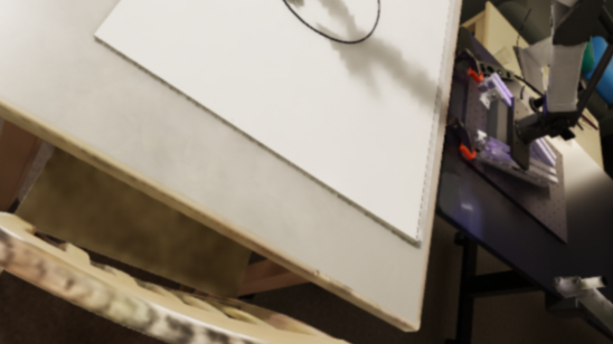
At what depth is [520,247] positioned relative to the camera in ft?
3.482

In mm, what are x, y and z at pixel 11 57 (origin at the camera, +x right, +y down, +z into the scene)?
(-320, -125, 502)

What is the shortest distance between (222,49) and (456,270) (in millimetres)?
1740

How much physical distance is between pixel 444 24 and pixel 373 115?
1.411ft

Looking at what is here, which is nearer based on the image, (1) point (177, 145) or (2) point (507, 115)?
(1) point (177, 145)

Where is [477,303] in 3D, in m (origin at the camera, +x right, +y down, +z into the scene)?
(0.798, 0.615, 2.080)

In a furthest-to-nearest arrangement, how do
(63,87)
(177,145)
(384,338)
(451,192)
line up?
(384,338)
(451,192)
(177,145)
(63,87)

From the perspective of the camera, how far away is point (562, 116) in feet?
3.220

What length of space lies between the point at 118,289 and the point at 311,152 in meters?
0.399

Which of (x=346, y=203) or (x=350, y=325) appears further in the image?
(x=350, y=325)

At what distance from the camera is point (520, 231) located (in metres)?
1.083

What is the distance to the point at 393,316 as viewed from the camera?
71.8cm

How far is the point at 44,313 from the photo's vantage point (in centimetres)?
109.2

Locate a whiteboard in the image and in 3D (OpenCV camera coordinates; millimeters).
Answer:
(170, 24), at (-187, -205, 630)

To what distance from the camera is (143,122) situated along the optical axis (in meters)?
0.569

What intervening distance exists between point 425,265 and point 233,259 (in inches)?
14.99

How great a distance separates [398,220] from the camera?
2.549 feet

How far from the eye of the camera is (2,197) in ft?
3.324
